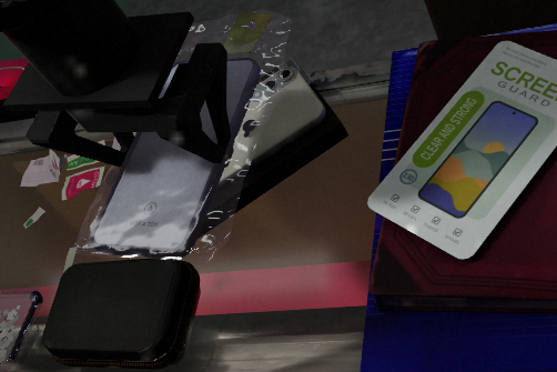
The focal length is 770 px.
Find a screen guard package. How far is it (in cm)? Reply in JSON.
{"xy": [456, 198], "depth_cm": 49.5}
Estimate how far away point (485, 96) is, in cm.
53.5
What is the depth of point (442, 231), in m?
0.485
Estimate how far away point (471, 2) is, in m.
0.924
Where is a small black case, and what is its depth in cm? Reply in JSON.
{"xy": [98, 301], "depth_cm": 55.6}
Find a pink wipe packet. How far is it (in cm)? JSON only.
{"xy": [97, 173], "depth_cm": 69.1}
